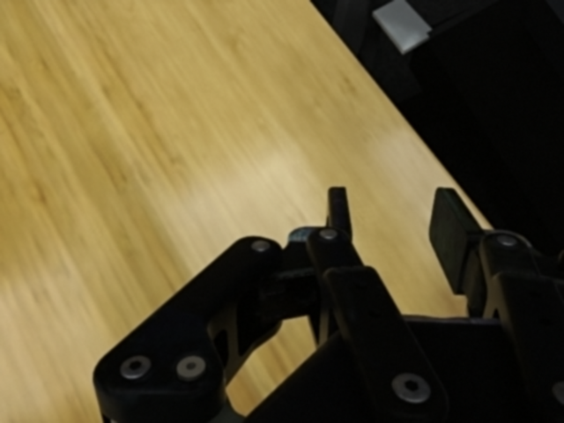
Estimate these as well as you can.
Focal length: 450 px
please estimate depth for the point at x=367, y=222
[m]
around 0.252 m

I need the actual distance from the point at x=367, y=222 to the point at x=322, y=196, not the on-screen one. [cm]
around 2.9 cm

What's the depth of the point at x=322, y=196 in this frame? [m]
around 0.257 m

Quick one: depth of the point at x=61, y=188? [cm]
around 27.2 cm

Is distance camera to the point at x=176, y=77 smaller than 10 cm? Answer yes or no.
no

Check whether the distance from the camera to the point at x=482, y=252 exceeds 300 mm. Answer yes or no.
no

